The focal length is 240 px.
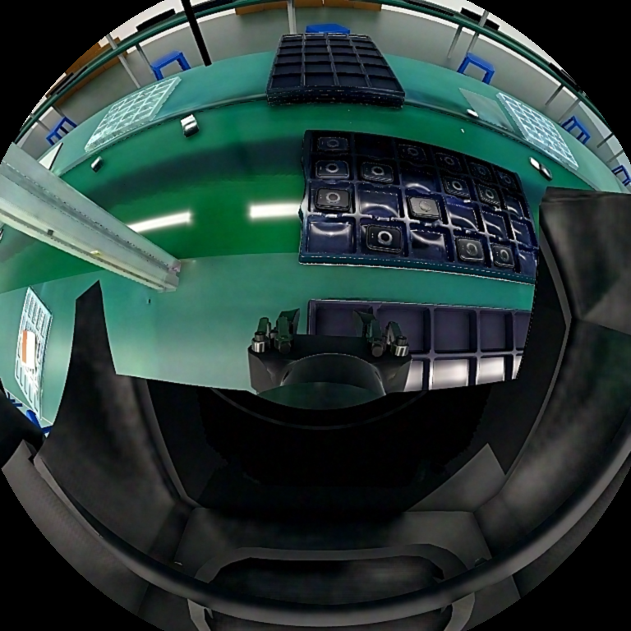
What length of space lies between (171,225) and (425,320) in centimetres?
41.3

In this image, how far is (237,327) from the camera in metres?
0.310

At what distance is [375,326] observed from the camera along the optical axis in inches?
5.98

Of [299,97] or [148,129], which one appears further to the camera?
[148,129]

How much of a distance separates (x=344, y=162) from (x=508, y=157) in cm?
43.9

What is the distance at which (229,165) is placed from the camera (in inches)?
13.69

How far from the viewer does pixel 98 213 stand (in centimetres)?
14.9

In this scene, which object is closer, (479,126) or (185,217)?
(185,217)

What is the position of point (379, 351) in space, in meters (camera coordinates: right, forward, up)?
(0.034, 0.123, -0.019)

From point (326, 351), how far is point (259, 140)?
0.422m

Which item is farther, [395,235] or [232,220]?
[232,220]

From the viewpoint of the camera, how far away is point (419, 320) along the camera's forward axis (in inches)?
11.12

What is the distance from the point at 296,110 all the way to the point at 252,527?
0.562 meters

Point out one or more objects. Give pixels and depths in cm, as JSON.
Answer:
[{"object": "metal post", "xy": [73, 223], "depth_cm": 12.1}, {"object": "compartment tray", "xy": [42, 327], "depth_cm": 31.1}]

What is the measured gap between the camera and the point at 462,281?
1.031 ft

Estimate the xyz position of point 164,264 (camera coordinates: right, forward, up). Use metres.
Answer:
(-0.210, 0.285, 0.070)

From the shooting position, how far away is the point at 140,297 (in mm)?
317

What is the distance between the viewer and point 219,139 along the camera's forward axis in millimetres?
359
